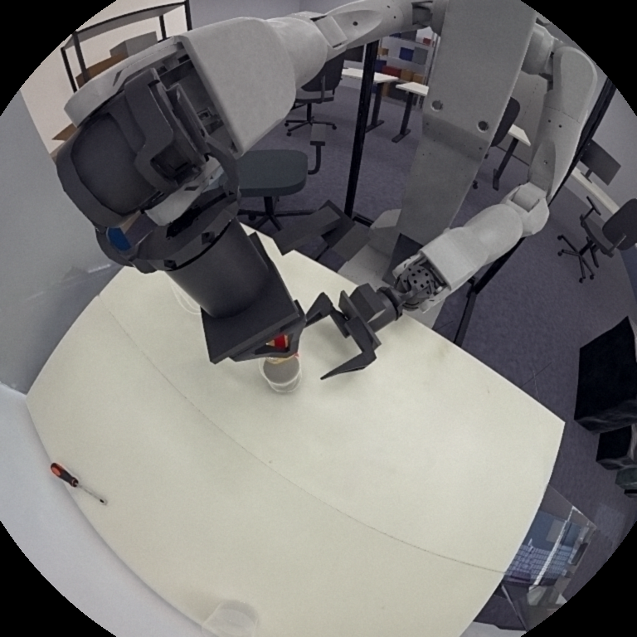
What is the distance between the camera and pixel 244,518?
Answer: 32.9 cm.
I'm trying to figure out if pixel 188,192 or pixel 66,437 is closer to the camera. Which?
Answer: Pixel 188,192.
checking depth order, pixel 292,311 or pixel 531,410 nearer the camera?
Answer: Pixel 292,311.
If I'm looking through this camera, how far away is pixel 158,321?
Answer: 49.0 cm.
